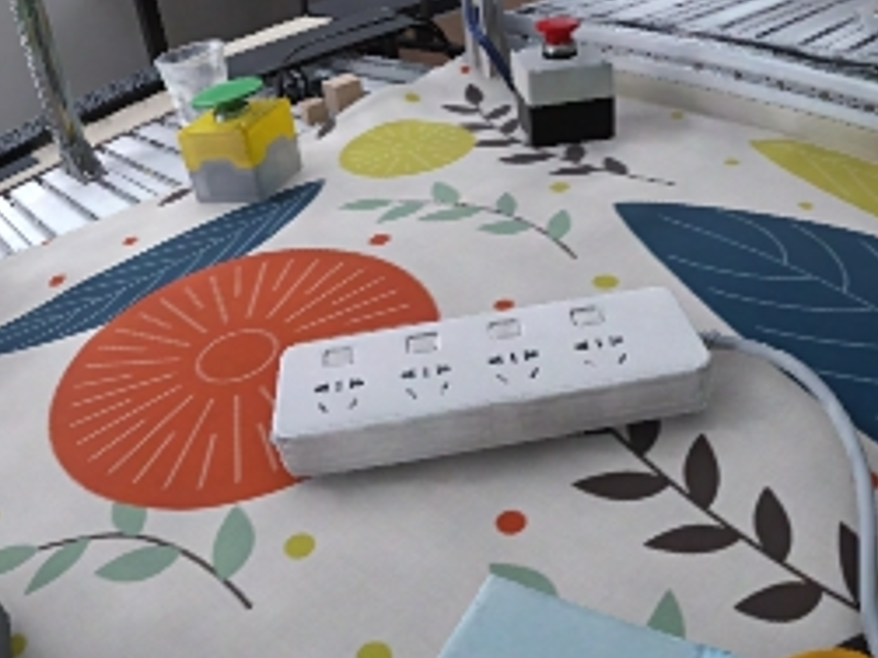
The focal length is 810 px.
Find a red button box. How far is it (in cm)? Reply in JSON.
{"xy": [582, 85], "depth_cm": 61.9}
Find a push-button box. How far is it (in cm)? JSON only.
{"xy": [257, 155], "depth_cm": 60.2}
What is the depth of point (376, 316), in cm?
47.6
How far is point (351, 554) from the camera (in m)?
0.333
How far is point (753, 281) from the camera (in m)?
0.465
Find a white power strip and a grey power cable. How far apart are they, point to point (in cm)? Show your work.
White power strip: at (365, 414), depth ≈ 35.8 cm
Grey power cable: at (858, 460), depth ≈ 31.2 cm
Difference in the image plane ≈ 21.0 cm
Depth difference = 35.8 - 31.2 = 4.6 cm
Straight-line distance = √(difference in the image plane² + depth difference²) = √(21.0² + 4.6²) = 21.5 cm
